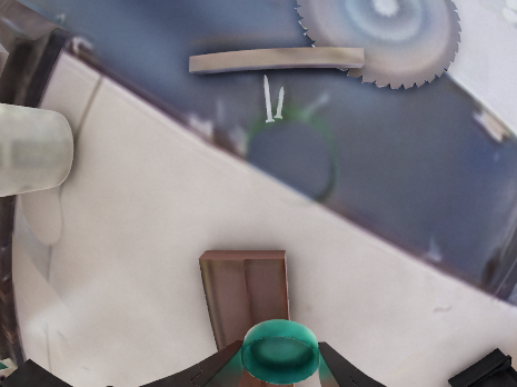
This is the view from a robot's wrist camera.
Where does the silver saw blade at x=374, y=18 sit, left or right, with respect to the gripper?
Right.
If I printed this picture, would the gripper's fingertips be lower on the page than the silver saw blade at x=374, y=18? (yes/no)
Yes.
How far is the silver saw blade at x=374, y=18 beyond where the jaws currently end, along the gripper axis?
0.044 m more.
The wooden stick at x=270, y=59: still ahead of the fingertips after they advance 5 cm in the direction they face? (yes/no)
no
